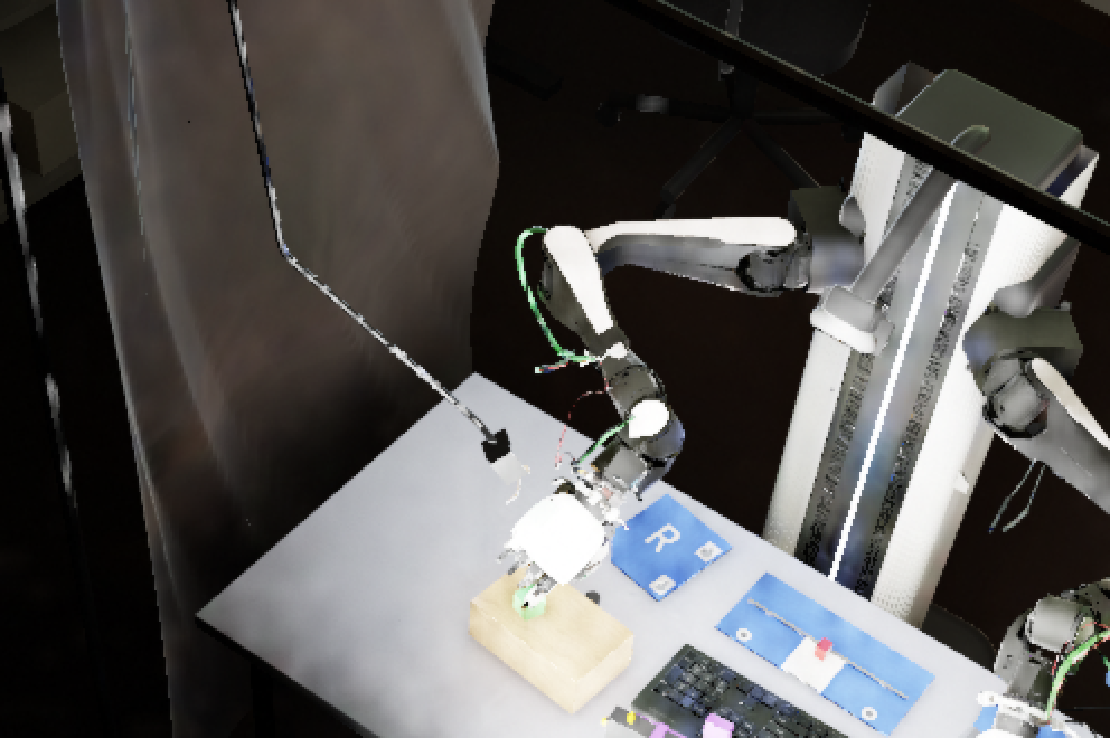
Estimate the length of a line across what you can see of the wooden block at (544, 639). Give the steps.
True size ≈ 13.2 cm
Edge pixels: (518, 673), (581, 592)
Size in the image = √((581 - 518)² + (673 - 592)²) = 103 px
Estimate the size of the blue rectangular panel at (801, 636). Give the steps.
True size ≈ 27.6 cm
Edge pixels: (741, 598), (911, 706)
Size in the image = √((911 - 741)² + (706 - 598)²) = 201 px
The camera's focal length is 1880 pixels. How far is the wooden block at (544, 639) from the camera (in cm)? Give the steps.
Depth = focal length · true size / size in the image = 1880 · 13.2 / 103 = 240.9 cm
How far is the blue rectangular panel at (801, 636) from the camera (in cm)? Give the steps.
Depth = focal length · true size / size in the image = 1880 · 27.6 / 201 = 258.1 cm
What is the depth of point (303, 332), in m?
2.75
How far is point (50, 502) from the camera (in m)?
3.48
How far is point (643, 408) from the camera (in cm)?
223.0
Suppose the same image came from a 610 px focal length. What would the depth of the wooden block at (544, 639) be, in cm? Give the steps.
Depth = focal length · true size / size in the image = 610 · 13.2 / 103 = 78.2 cm
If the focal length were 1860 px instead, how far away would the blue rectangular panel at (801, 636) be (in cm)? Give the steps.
Depth = focal length · true size / size in the image = 1860 · 27.6 / 201 = 255.4 cm
